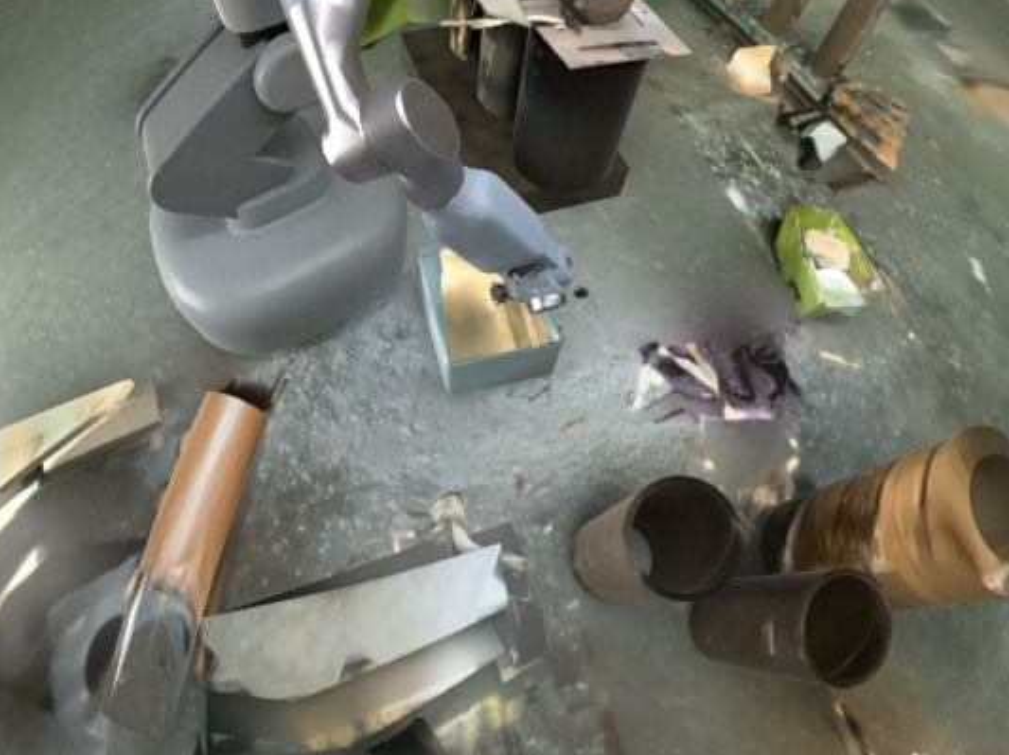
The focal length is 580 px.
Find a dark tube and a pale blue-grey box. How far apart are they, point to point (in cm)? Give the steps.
Dark tube: pixel (703, 561), depth ≈ 89.1 cm
Pale blue-grey box: pixel (508, 371), depth ≈ 119.2 cm
Offset across the image ≈ 45.5 cm
Depth offset = 119.2 - 89.1 = 30.1 cm
Total distance = √(offset across the image² + depth offset²) = √(45.5² + 30.1²) = 54.6 cm
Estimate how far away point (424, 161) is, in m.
0.543
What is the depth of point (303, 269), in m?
1.014
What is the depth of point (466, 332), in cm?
111.7
